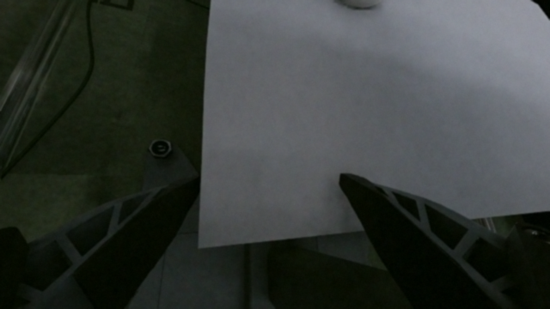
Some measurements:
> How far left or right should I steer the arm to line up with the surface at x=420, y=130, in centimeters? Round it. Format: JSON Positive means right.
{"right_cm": 13}
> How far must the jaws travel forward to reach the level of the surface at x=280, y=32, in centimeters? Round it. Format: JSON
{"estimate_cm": 8}
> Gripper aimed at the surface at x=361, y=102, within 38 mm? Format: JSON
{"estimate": false}
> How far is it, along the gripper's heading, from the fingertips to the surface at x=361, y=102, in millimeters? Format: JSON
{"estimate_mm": 61}
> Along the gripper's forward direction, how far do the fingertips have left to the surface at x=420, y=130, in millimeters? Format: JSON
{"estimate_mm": 65}
